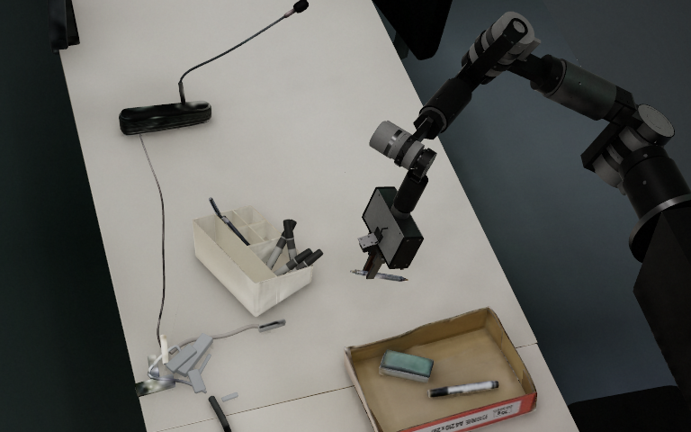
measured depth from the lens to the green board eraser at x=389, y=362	2.5m
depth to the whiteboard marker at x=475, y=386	2.5m
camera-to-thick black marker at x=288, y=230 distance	2.7m
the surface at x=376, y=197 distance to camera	2.4m
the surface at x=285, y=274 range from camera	2.6m
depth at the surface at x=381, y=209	2.4m
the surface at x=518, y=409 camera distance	2.5m
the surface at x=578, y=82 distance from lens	2.5m
